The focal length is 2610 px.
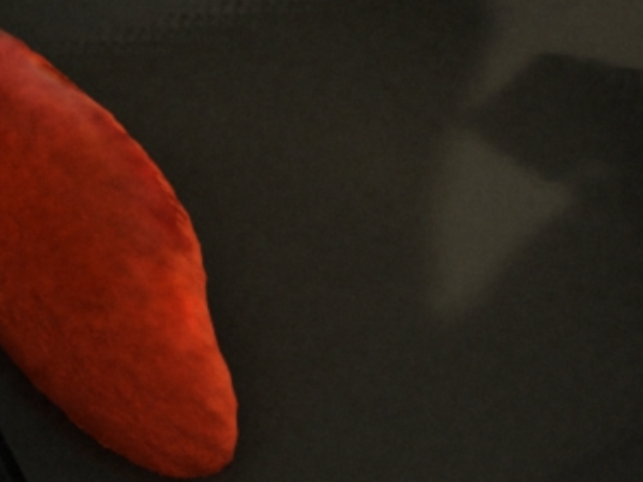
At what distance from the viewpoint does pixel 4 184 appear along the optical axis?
0.50 metres

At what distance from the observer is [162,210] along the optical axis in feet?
1.62

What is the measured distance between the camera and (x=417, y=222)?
54.1cm

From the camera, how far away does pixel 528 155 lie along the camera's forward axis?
21.96 inches

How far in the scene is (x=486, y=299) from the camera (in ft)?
1.73

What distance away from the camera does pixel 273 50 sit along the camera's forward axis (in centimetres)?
57.4

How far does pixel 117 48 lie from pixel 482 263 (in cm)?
9.7

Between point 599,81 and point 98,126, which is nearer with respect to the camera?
point 98,126

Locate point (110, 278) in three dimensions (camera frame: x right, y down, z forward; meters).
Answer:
(-0.040, 0.007, 0.490)

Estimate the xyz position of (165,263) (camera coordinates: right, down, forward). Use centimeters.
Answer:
(-2.9, 0.4, 49.1)

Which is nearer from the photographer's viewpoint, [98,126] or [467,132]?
[98,126]

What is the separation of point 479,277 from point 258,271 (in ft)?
0.15

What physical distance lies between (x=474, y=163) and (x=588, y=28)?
0.176 ft

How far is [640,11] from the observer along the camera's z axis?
593mm

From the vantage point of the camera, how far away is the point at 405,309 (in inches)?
20.62

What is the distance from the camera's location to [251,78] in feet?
1.86

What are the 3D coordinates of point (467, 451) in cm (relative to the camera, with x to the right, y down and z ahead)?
(2.8, 4.0, 50.0)

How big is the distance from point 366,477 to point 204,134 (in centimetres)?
9.6

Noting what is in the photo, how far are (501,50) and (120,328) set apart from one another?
0.14 m

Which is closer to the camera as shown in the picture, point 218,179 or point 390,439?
point 390,439
